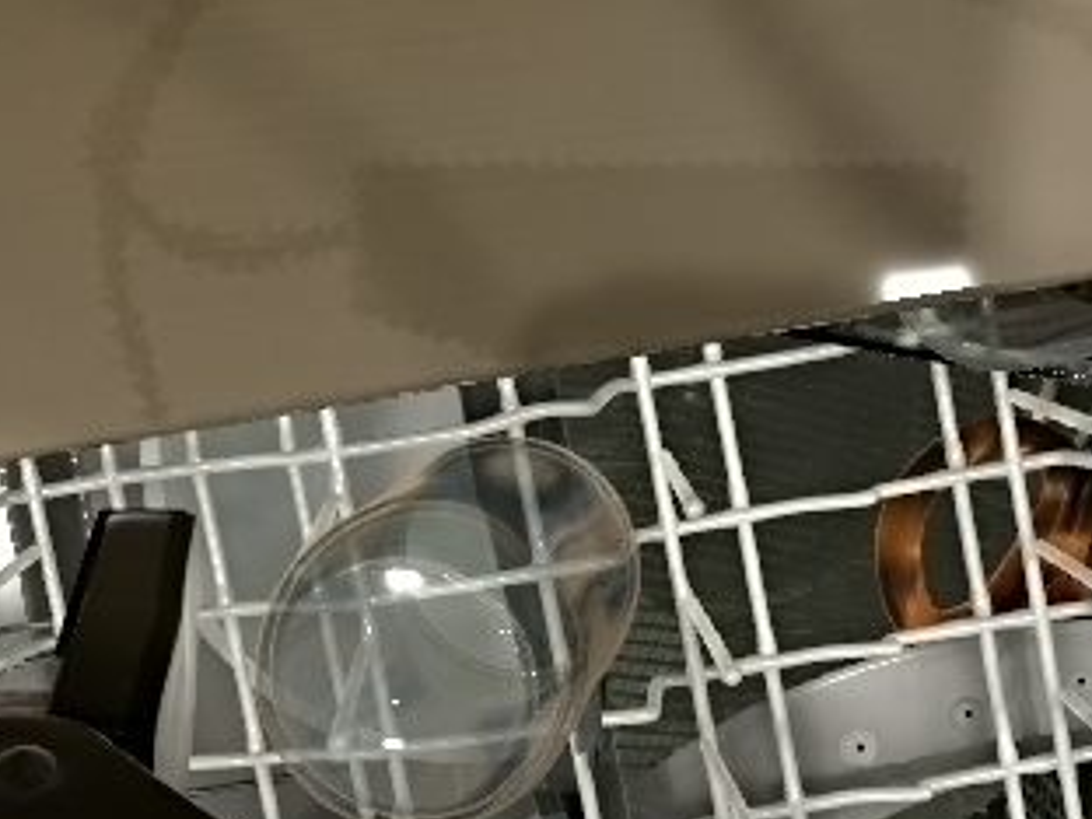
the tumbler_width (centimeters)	6
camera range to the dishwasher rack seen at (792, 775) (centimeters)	54
